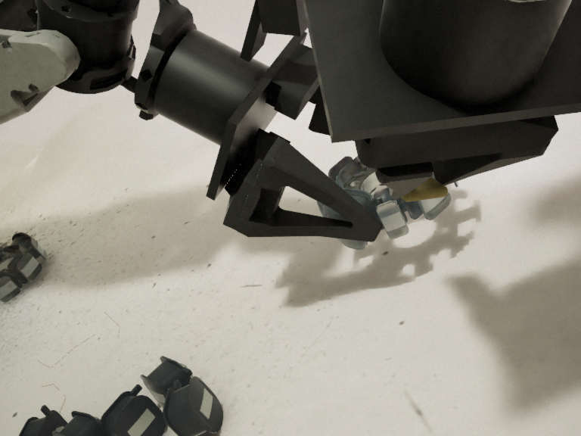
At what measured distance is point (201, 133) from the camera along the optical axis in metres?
0.484

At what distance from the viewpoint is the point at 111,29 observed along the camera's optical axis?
1.547ft

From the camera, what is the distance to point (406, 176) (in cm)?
28.5

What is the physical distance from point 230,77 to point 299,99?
1.66 inches

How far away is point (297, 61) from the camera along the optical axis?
48.4 cm

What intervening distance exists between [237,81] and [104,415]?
0.215m

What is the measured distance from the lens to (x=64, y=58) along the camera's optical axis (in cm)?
46.2

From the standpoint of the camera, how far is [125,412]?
0.470 metres

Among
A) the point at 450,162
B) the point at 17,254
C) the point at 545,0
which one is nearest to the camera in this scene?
the point at 545,0

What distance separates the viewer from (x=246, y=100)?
0.447 metres

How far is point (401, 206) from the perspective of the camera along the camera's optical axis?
1.515 feet

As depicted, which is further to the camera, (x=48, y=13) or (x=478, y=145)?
(x=48, y=13)

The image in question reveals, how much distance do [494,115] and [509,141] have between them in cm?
2.4

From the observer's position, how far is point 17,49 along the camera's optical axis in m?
0.468

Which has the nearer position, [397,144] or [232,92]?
[397,144]

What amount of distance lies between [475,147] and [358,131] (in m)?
0.050

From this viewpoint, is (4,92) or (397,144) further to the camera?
(4,92)

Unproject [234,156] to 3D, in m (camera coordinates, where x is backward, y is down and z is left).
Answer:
(-0.470, -0.036, 0.033)

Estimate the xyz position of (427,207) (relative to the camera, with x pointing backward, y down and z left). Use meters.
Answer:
(-0.450, -0.006, -0.078)

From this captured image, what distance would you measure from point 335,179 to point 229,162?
81mm

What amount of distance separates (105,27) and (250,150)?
4.40 inches

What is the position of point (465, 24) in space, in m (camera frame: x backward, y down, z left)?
(-0.229, -0.056, -0.050)

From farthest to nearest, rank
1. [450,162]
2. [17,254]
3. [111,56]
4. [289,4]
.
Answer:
[17,254], [111,56], [289,4], [450,162]
